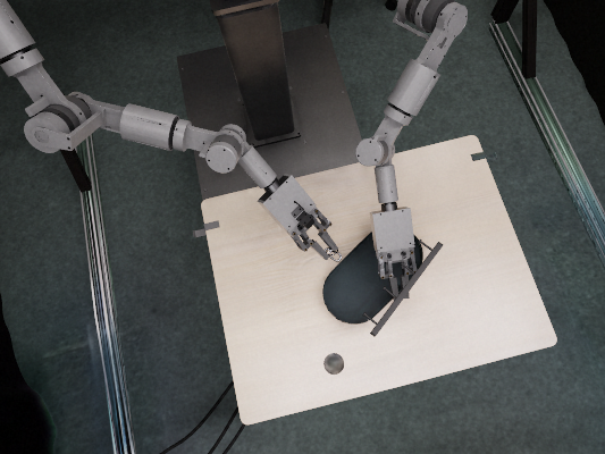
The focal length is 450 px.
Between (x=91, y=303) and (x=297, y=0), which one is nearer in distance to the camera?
(x=91, y=303)

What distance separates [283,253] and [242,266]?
113mm

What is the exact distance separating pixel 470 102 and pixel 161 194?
1424mm

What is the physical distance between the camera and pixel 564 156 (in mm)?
1854

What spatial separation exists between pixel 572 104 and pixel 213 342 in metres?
1.846

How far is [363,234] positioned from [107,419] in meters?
1.243

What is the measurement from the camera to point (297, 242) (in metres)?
1.030

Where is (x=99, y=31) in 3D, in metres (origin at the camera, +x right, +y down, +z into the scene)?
(-0.993, -0.957, 2.218)

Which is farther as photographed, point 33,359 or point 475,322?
point 33,359

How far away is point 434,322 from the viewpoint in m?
1.135

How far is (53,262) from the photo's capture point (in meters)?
1.890

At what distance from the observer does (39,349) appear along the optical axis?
1.791m

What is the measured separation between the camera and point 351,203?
123.6 cm

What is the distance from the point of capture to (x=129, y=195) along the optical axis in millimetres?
1960

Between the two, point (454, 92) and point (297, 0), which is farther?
point (297, 0)

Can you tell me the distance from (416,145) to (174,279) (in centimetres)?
117.3

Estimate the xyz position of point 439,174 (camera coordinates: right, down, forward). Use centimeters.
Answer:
(38.2, -14.7, 124.9)

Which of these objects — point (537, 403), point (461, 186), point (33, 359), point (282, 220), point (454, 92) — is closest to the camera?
point (282, 220)

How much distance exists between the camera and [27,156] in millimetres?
2039

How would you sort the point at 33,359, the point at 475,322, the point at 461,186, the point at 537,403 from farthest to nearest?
the point at 33,359, the point at 537,403, the point at 461,186, the point at 475,322

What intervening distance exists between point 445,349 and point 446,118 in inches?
47.70

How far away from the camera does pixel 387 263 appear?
107.0 cm

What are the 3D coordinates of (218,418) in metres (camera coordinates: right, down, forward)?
(-0.313, 0.713, 1.686)
